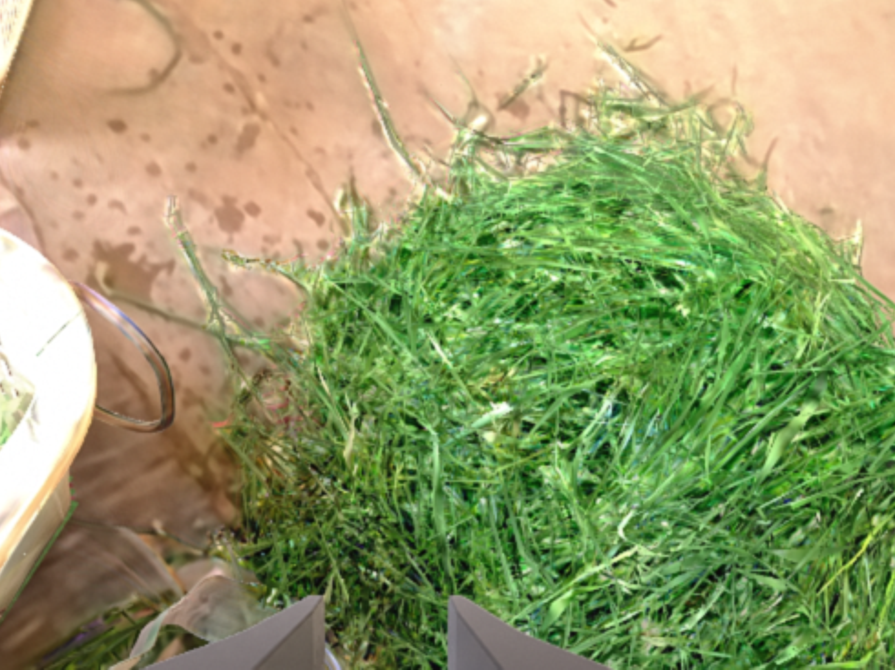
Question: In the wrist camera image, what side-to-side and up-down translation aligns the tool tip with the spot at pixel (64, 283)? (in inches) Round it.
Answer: 5 inches to the left and 2 inches up in the gripper's frame.

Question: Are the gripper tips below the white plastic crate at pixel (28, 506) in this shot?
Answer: Yes.

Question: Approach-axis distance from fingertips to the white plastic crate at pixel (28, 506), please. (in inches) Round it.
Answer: The white plastic crate at pixel (28, 506) is 5 inches ahead.

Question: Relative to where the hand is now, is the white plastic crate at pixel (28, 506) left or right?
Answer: I'd say left.

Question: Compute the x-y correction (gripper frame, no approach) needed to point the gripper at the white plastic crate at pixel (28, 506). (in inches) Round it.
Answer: To line the gripper up with the white plastic crate at pixel (28, 506) in its own frame, it should move 5 inches to the left and 1 inch down.

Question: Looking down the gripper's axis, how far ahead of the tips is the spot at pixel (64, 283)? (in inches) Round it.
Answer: It's 6 inches.

